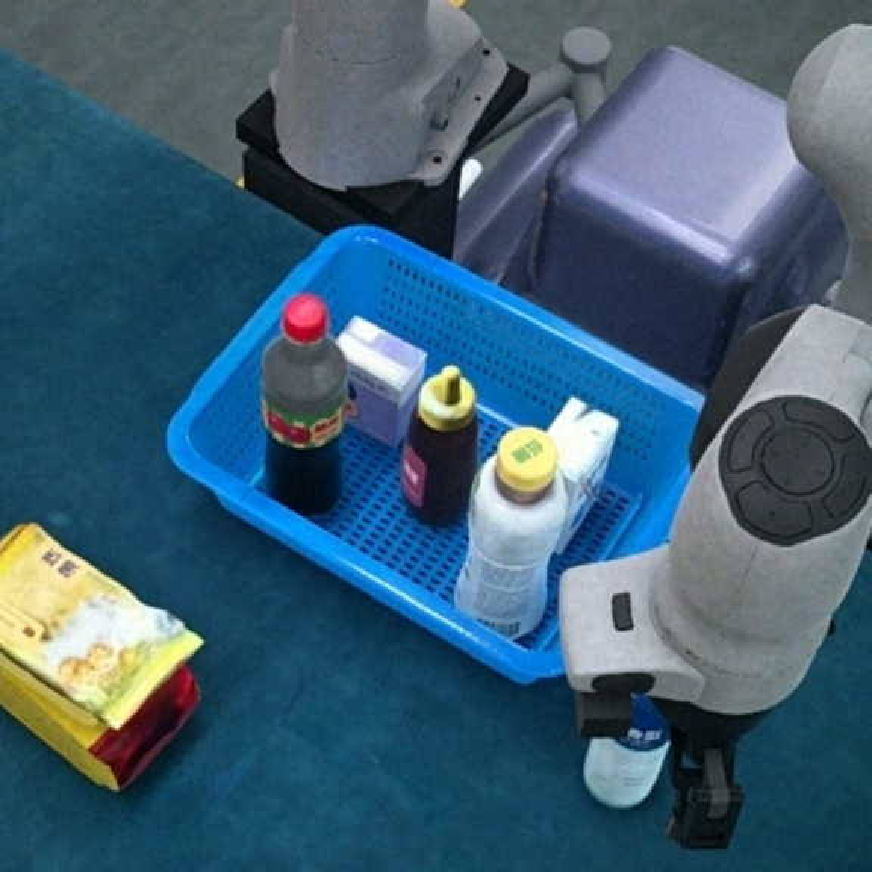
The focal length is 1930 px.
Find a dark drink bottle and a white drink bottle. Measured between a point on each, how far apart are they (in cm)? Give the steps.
Dark drink bottle: at (295, 397), depth: about 132.9 cm
White drink bottle: at (495, 577), depth: about 135.3 cm
Offset in the image plane: about 18.8 cm
Depth offset = 135.3 - 132.9 = 2.4 cm
Total distance = sqrt(offset in the image plane^2 + depth offset^2) = sqrt(18.8^2 + 2.4^2) = 19.0 cm
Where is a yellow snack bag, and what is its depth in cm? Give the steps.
Pixel: (111, 669)
Opposite edges: (30, 686), (106, 577)
Apparent span = sqrt((106 - 30)^2 + (686 - 577)^2) = 133 px
Real span: about 9.0 cm
Depth = focal length * real span / apparent span = 1930 * 9.0 / 133 = 130.6 cm
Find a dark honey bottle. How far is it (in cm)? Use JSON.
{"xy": [435, 491], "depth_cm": 142.4}
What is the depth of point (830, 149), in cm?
122.5
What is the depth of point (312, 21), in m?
1.517
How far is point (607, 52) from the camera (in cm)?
196.9
